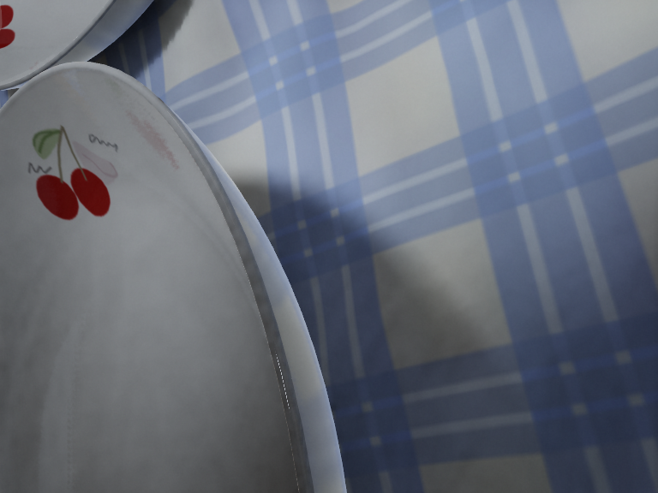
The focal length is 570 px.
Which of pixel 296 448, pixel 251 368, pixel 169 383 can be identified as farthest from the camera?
pixel 169 383

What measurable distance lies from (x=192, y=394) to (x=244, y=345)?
0.023 metres

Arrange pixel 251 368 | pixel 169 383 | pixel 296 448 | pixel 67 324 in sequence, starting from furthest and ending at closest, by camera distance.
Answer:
pixel 67 324, pixel 169 383, pixel 251 368, pixel 296 448

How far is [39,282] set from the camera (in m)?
0.177

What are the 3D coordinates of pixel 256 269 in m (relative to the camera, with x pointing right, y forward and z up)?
(-0.009, 0.070, -0.003)

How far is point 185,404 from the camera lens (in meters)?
0.125

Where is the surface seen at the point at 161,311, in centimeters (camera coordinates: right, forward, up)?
(-4.0, 13.5, -1.6)

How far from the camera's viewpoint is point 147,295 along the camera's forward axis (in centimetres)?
14.0

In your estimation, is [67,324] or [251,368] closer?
[251,368]

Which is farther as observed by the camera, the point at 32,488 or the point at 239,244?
the point at 32,488

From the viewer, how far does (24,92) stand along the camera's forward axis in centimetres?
13.4

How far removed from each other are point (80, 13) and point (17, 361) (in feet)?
0.443

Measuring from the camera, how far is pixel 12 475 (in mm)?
183

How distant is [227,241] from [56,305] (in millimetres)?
92

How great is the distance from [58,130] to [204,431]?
0.269 ft

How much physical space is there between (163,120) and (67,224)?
8.7 centimetres

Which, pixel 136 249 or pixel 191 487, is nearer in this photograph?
pixel 191 487

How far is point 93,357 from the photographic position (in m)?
0.157

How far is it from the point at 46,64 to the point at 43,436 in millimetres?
118

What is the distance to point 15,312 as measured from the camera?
0.183 meters

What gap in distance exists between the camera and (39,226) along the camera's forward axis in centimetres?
16.8

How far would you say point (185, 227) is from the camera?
0.125 m

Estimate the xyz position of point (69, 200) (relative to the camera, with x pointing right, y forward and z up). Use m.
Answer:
(-0.072, 0.158, 0.013)
